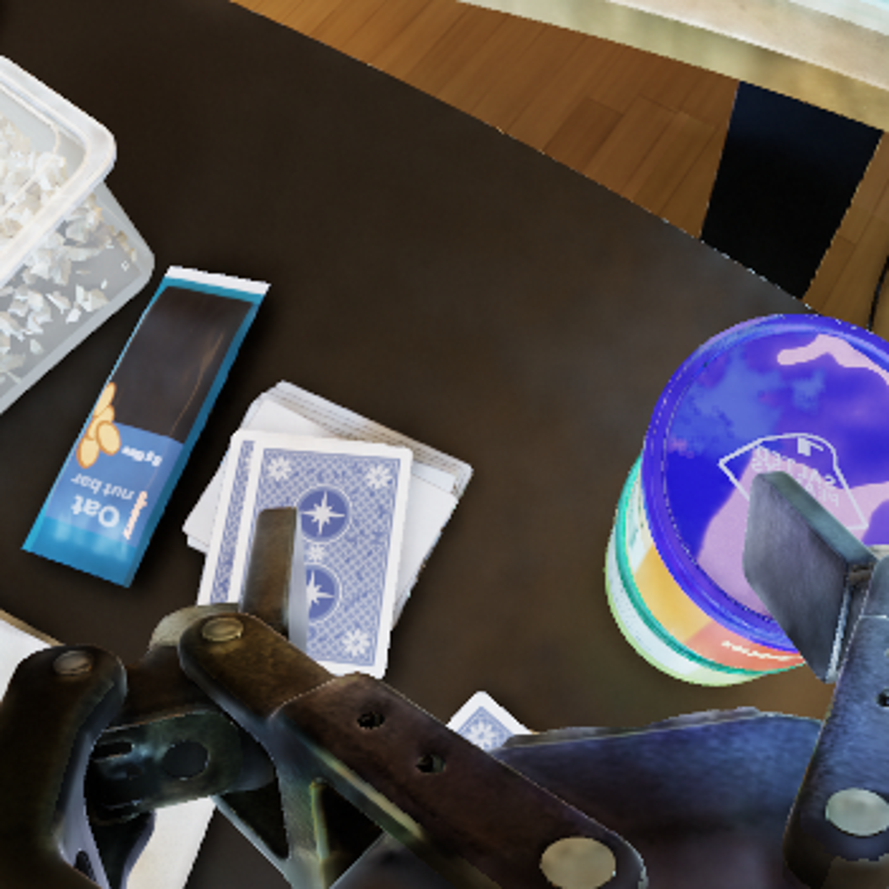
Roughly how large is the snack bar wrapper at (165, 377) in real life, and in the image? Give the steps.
True span ≈ 13.7 cm
Endpoints: (76, 567), (214, 274)
Span in pixels = √((214 − 76)² + (567 − 274)²) = 324 px
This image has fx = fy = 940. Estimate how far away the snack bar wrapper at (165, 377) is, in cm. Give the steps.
Depth = focal length × true span / span in pixels = 940 × 13.7 / 324 = 39.7 cm
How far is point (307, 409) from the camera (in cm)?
37.3
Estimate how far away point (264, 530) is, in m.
0.14
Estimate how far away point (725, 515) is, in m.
0.21
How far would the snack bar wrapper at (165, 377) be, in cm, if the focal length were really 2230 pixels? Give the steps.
Depth = focal length × true span / span in pixels = 2230 × 13.7 / 324 = 94.3 cm
